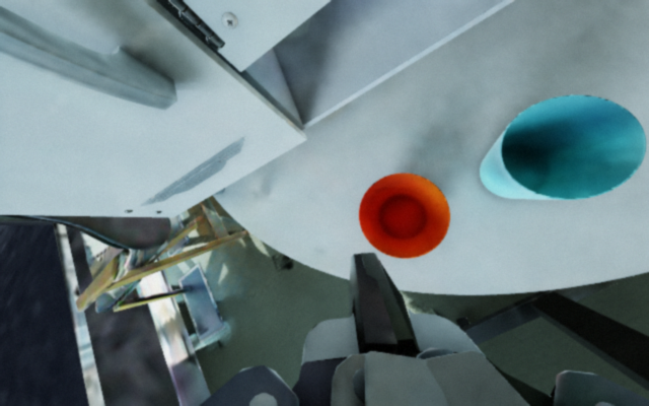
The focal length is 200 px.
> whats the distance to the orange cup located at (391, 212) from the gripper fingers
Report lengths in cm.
My estimate: 19.9 cm.
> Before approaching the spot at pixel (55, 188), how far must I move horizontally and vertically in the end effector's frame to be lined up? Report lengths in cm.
In the tool frame, pointing the fingers straight at the spot at pixel (55, 188) calls for a shift of 24.9 cm left and 1.3 cm up.
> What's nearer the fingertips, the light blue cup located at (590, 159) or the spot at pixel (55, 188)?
The light blue cup located at (590, 159) is nearer.
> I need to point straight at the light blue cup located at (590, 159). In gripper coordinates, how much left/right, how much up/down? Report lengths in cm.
The gripper should go 20.3 cm right and 3.7 cm up.
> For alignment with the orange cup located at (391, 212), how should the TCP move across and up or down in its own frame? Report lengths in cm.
The sideways and vertical offset from the gripper's axis to the orange cup located at (391, 212) is 7.3 cm right and 3.5 cm down.
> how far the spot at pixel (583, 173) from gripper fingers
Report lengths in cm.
roughly 22.6 cm
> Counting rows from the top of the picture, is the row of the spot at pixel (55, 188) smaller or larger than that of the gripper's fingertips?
The row number is smaller for the spot at pixel (55, 188).
